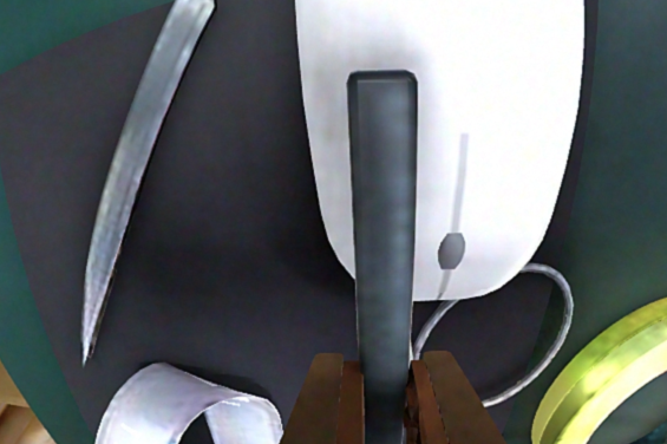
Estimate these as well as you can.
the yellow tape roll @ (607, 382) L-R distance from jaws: 7.9 centimeters right
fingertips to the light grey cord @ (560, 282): 7.9 centimeters
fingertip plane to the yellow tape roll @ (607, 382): 4.7 centimeters
